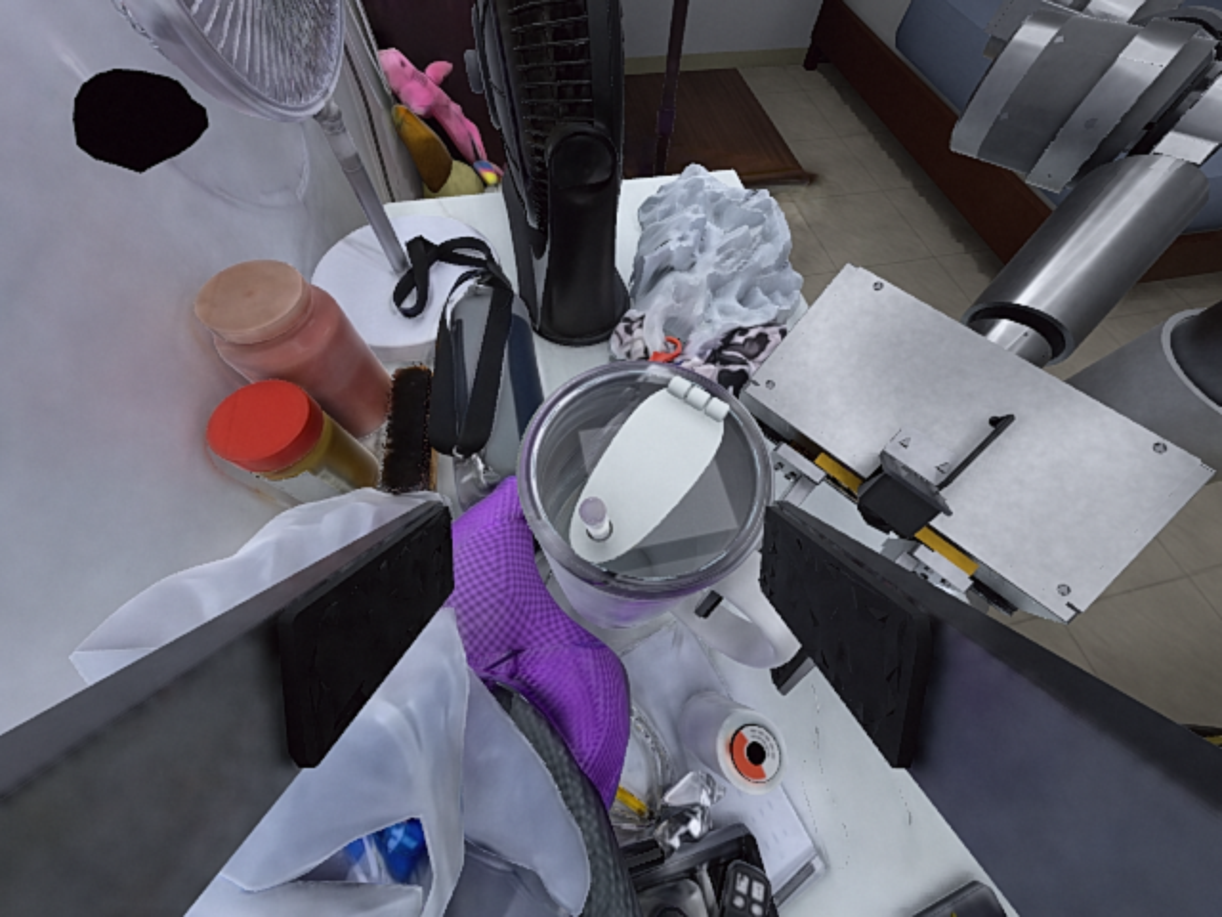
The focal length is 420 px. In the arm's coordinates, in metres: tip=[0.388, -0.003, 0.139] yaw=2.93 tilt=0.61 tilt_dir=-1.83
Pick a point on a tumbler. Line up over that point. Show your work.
Tumbler: pixel (688, 459)
Where the gripper would land: (603, 579)
Offset right in the picture ≈ 0.033 m
Offset up in the picture ≈ 0.047 m
Picture right, in the arm's axes = (cos(yaw), sin(yaw)) = (cos(2.93), sin(2.93)) = (-0.978, 0.210)
Picture up, in the arm's axes = (-sin(yaw), cos(yaw)) = (-0.210, -0.978)
Move = offset right × picture right + offset up × picture up = 0.033 × (-0.978, 0.210) + 0.047 × (-0.210, -0.978) = (-0.042, -0.039) m
Goal = tip + move = (0.388, -0.003) + (-0.042, -0.039) = (0.346, -0.042) m
Distance to move = √((-0.042)² + (-0.039)²) = 0.057 m
Lined up before moving (within 0.02 m)? 0.057 ≥ 0.02, so no
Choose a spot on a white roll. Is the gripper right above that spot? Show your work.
White roll: pixel (757, 757)
Where the gripper would land: (603, 579)
Offset right in the picture ≈ 0.097 m
Offset up in the picture ≈ -0.078 m
Picture right, in the arm's axes = (cos(yaw), sin(yaw)) = (cos(2.93), sin(2.93)) = (-0.978, 0.210)
Picture up, in the arm's axes = (-sin(yaw), cos(yaw)) = (-0.210, -0.978)
Move = offset right × picture right + offset up × picture up = 0.097 × (-0.978, 0.210) + (-0.078) × (-0.210, -0.978) = (-0.078, 0.097) m
Goal = tip + move = (0.388, -0.003) + (-0.078, 0.097) = (0.310, 0.094) m
Distance to move = √((-0.078)² + 0.097²) = 0.124 m
Lined up (within 0.02 m)? 0.124 ≥ 0.02, so no
